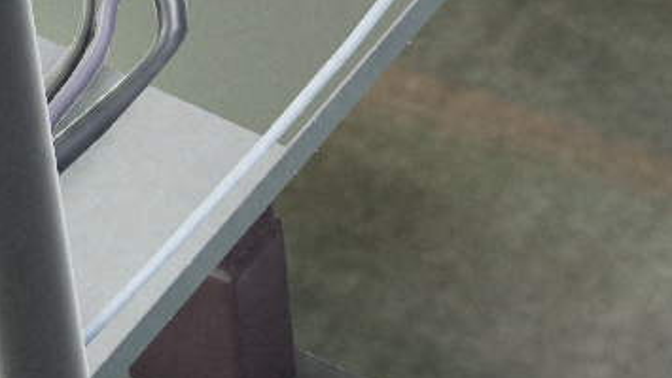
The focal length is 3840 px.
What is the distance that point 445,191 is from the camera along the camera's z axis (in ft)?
7.576

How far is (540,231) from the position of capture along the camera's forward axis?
2.284 metres

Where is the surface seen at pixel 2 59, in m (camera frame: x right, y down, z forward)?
(-0.090, -0.035, 1.031)

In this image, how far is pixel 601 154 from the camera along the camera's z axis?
2.323 m

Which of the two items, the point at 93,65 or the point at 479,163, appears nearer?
the point at 93,65

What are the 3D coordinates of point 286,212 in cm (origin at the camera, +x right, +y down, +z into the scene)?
(-3.0, 1.4, 230.5)

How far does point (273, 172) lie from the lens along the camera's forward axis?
131.7 cm

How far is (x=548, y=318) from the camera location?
223.8 cm

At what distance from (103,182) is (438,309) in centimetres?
94.7

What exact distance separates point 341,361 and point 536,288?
0.126 meters

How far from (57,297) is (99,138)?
224 millimetres

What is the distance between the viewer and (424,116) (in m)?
2.352

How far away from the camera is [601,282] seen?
2255mm

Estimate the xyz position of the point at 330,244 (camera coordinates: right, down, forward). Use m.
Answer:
(-0.003, 0.033, 2.286)

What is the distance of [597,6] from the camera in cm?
240.7

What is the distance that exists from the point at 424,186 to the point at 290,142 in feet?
3.261

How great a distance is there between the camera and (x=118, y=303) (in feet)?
3.784

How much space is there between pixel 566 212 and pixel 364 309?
0.460ft

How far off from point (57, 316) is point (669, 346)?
1140 mm
